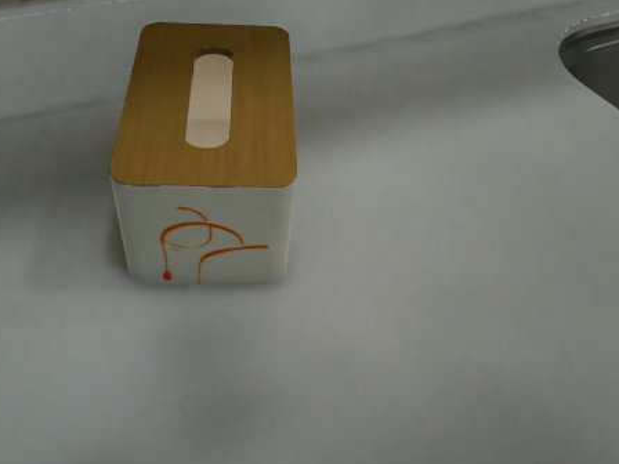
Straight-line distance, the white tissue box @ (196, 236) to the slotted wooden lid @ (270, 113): 10.8 centimetres.
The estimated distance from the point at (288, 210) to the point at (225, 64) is 21.8 centimetres.
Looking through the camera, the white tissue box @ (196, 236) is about 53.7 centimetres away.
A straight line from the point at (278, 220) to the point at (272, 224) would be 0.5 centimetres long.
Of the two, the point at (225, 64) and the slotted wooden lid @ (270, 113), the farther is the point at (225, 64).
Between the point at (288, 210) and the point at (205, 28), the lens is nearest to the point at (288, 210).
